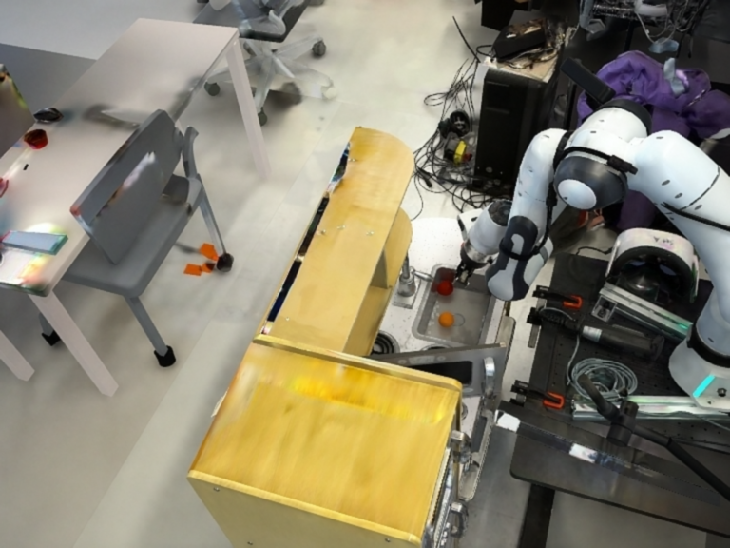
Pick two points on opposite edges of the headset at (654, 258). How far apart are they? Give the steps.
Real size ~ 18.6 cm
Edges: (613, 246), (698, 272)
Size in the image = sqrt((698 - 613)**2 + (272 - 246)**2) = 89 px
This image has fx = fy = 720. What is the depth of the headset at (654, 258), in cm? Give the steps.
Depth = focal length * real size / size in the image = 720 * 18.6 / 89 = 150.5 cm
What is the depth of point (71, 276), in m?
2.10
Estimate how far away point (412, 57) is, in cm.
349.4
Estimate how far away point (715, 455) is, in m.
1.41
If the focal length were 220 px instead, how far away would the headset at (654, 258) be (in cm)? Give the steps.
Depth = focal length * real size / size in the image = 220 * 18.6 / 89 = 46.0 cm
